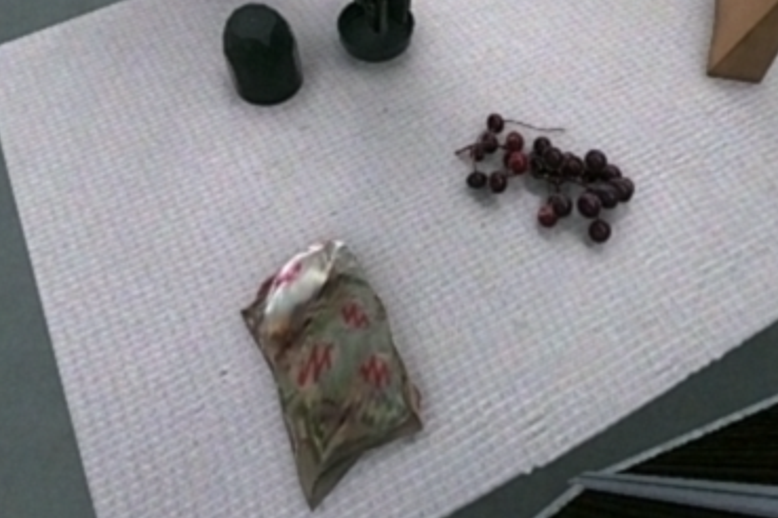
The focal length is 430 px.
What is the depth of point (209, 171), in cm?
42.1
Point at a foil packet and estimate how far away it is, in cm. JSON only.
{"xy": [319, 359], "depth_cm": 32.5}
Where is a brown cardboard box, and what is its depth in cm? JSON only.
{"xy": [743, 13], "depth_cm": 41.3}
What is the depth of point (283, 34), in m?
0.40
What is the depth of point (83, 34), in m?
0.49
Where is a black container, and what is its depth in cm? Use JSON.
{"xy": [262, 68], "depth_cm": 40.4}
